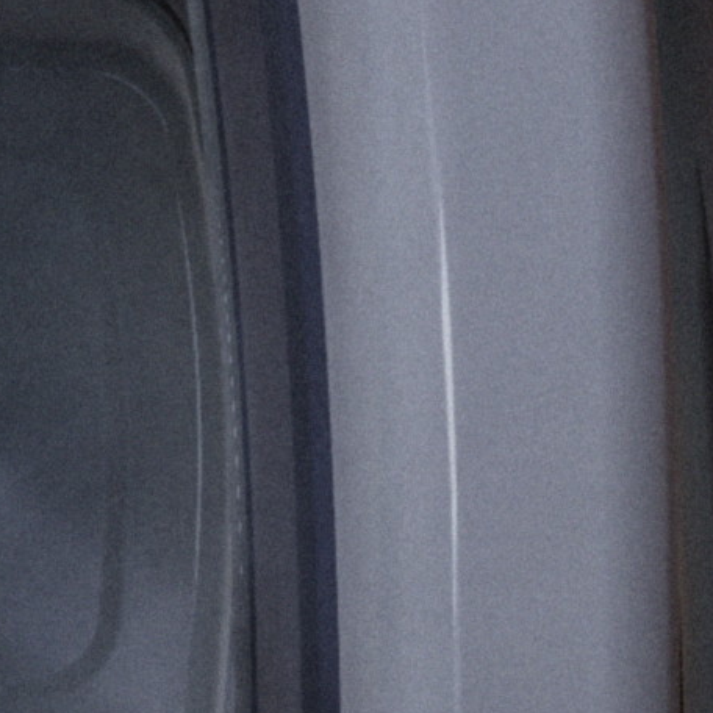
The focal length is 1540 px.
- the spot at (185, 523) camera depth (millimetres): 269
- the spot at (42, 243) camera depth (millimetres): 270
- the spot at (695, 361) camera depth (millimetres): 86
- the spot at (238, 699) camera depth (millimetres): 163
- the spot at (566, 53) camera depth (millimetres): 66
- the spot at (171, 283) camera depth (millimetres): 270
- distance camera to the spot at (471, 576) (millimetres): 66
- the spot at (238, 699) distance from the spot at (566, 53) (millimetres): 110
